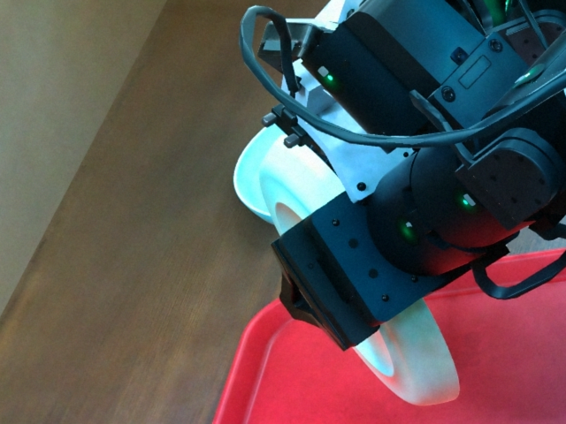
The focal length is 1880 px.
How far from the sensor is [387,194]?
3.003ft

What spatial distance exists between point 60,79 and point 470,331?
20.59 inches

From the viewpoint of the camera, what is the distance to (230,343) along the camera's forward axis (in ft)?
4.43

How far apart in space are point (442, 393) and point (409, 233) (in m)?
0.18

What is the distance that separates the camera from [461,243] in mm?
886

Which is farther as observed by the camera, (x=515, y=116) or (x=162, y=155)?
(x=162, y=155)

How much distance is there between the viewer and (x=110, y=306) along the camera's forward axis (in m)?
1.44

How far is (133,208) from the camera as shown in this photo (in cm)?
154.8

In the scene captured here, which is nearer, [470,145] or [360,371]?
[470,145]

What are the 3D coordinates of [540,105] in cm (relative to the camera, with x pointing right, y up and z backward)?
(10.5, 4.3, -76.8)

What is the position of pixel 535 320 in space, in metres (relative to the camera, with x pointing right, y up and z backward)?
(0.168, -0.072, -1.252)

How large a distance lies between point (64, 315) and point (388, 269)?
56.6cm

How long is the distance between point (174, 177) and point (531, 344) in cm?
43.4

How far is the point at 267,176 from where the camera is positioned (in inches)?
42.52

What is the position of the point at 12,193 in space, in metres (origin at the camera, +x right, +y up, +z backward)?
(-0.220, 0.015, -1.529)

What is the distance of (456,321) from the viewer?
127.8 centimetres

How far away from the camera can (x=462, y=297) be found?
51.13 inches

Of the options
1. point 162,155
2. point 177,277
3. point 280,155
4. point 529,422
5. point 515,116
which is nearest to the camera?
point 515,116

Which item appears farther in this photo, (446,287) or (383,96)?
(446,287)

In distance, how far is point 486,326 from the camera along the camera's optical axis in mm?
1264

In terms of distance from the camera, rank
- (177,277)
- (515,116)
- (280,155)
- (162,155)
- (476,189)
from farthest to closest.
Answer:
1. (162,155)
2. (177,277)
3. (280,155)
4. (476,189)
5. (515,116)

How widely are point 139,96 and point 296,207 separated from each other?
67.2cm

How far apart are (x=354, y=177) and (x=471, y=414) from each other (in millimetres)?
310
